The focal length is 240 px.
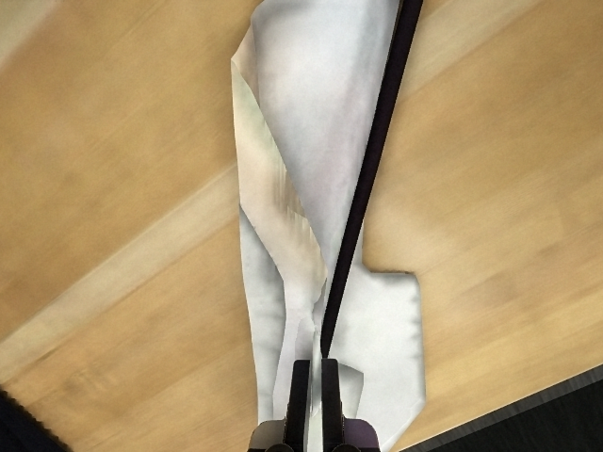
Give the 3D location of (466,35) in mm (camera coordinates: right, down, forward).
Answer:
(86, -98, 117)

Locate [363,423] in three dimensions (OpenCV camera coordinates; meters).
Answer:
(0.024, 0.074, 0.089)

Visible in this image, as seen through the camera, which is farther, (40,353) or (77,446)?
(77,446)

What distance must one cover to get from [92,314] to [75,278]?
1.19 inches

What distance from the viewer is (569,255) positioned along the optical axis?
0.480 ft

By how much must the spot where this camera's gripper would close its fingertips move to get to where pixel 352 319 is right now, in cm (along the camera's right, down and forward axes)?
(3.0, -0.7, 4.9)

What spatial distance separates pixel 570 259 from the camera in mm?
147

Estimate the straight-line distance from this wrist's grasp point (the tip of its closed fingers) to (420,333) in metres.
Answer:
0.10

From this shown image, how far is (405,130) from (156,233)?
0.17 meters

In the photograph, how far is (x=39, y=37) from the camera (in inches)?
5.39

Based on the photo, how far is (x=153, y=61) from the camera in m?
0.14

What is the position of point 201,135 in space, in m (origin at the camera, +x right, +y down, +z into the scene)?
(-0.056, -0.052, 0.144)

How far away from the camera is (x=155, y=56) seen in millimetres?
134

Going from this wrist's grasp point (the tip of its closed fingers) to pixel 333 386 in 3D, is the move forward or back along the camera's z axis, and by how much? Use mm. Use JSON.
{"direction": "back", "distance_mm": 19}

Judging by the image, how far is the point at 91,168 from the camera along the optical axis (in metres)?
0.16

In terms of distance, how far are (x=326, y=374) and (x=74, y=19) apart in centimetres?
21.3

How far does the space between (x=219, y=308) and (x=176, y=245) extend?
5.3 centimetres

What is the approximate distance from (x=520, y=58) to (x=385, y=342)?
19.1 cm

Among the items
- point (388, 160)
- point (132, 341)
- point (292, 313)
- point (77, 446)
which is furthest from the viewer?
point (77, 446)

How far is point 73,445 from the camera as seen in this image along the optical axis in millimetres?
236

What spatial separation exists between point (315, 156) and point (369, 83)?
46 mm

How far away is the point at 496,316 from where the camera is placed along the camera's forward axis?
0.16m

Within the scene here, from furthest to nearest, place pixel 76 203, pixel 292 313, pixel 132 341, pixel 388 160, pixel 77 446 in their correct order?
pixel 77 446, pixel 132 341, pixel 76 203, pixel 388 160, pixel 292 313

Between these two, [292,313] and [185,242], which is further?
[185,242]

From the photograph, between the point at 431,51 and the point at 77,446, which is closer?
the point at 431,51

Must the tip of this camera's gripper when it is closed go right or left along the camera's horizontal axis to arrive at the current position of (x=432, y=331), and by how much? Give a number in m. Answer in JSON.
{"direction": "right", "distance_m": 0.091}

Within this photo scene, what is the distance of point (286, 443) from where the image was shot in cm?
8.3
